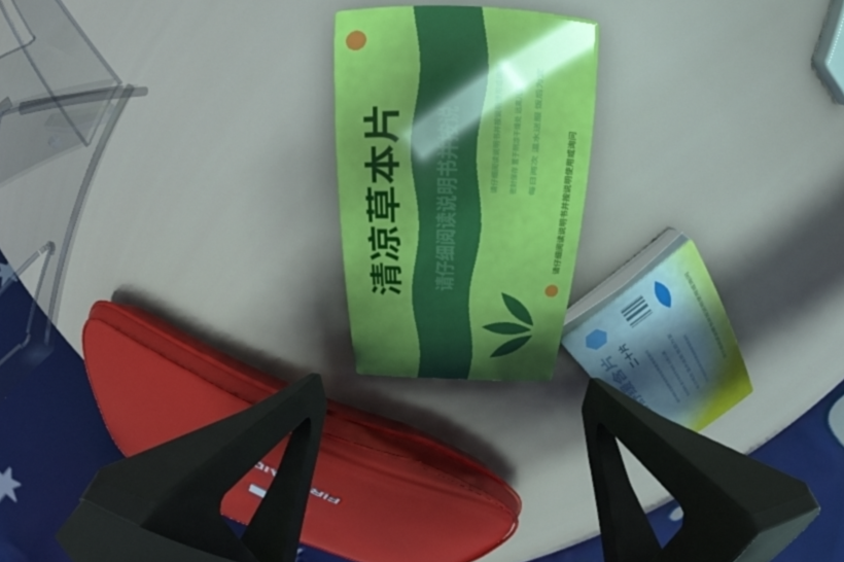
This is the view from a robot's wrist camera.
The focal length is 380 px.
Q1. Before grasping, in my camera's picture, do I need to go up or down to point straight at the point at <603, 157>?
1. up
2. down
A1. 1. up

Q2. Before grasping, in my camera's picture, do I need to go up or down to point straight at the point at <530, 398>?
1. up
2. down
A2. 2. down

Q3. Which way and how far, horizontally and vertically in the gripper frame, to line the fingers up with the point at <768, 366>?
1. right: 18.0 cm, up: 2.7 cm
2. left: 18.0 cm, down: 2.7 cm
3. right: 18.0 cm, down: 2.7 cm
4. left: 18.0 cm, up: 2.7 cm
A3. 3. right: 18.0 cm, down: 2.7 cm

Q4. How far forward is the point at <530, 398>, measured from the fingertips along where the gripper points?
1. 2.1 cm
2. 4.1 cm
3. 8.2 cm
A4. 2. 4.1 cm

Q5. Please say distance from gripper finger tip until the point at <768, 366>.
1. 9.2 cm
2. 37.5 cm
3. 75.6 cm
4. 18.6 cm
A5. 4. 18.6 cm

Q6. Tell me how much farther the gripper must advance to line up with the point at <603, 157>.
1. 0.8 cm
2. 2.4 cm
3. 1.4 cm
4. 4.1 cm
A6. 4. 4.1 cm

